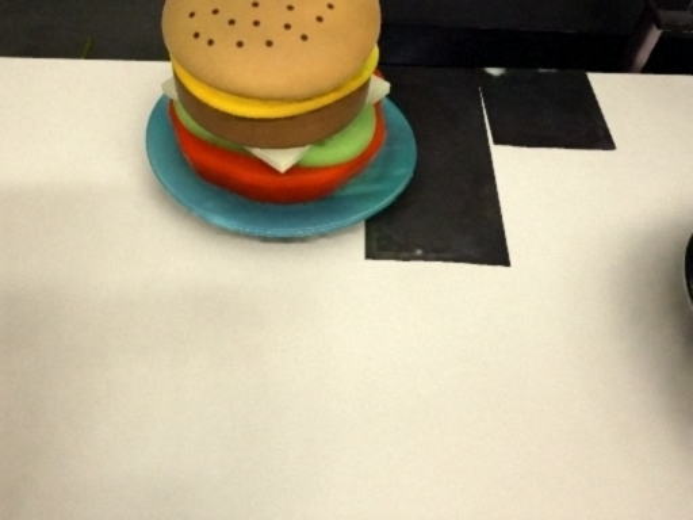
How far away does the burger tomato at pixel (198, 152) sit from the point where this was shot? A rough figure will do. 7 inches, roughly.
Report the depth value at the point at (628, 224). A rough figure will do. That's 8 inches.
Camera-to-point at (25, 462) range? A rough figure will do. It's about 6 inches away.
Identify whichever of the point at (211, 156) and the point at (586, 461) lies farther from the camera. Looks like the point at (211, 156).
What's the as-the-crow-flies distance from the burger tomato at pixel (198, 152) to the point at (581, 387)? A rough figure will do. approx 6 inches
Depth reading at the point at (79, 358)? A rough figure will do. Somewhere near 7 inches.
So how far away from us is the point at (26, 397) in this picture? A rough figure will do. Looks like 6 inches.
